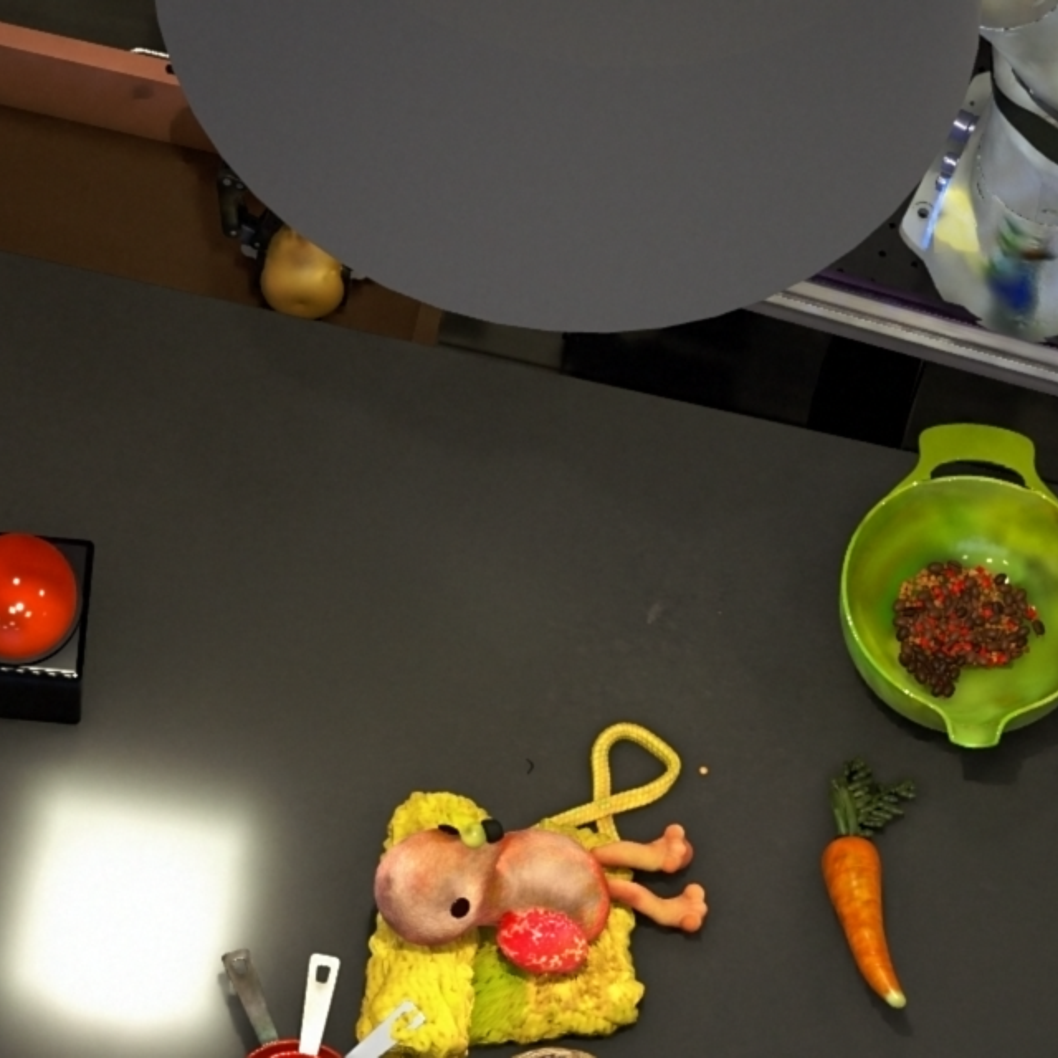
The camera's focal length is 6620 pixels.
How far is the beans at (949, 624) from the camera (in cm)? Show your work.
Physical span ≈ 9.6 cm
Edges: (900, 652), (1016, 587)
Span in the image = √((1016 − 900)² + (652 − 587)²) = 133 px
Distance from the camera = focal length × physical span / span in the image = 6620 × 9.6 / 133 = 477.8 cm
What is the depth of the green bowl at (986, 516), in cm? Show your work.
Physical span ≈ 19.5 cm
Edges: (897, 711), (1048, 488)
Span in the image = √((1048 − 897)² + (711 − 488)²) = 269 px
Distance from the camera = focal length × physical span / span in the image = 6620 × 19.5 / 269 = 479.9 cm
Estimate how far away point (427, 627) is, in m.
4.577
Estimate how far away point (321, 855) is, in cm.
449.0
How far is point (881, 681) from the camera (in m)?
4.508
